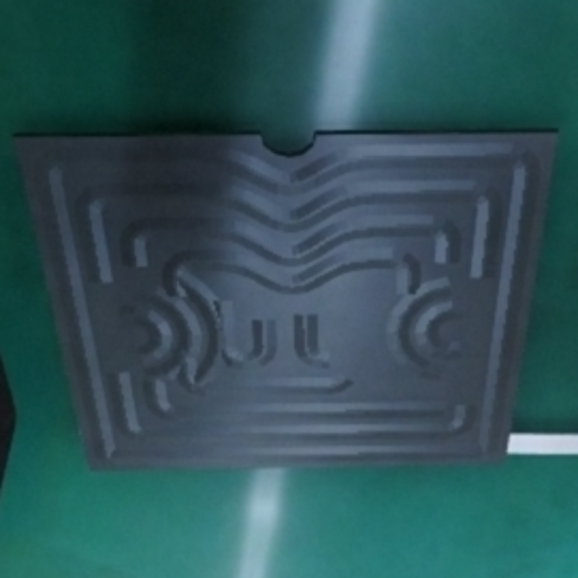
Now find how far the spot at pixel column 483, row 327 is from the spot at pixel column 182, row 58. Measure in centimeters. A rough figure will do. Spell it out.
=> Seven centimetres
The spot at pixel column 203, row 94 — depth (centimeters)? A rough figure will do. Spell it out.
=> Eleven centimetres
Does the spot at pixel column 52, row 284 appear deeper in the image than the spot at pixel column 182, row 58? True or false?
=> True
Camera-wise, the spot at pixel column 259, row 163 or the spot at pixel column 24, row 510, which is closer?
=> The spot at pixel column 259, row 163
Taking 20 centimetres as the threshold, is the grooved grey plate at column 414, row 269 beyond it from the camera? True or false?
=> False
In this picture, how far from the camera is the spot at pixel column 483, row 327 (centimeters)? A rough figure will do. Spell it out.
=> Thirteen centimetres
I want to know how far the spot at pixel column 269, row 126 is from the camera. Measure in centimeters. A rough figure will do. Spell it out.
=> Eleven centimetres
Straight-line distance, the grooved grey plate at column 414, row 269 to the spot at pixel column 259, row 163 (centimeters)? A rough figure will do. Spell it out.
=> Three centimetres
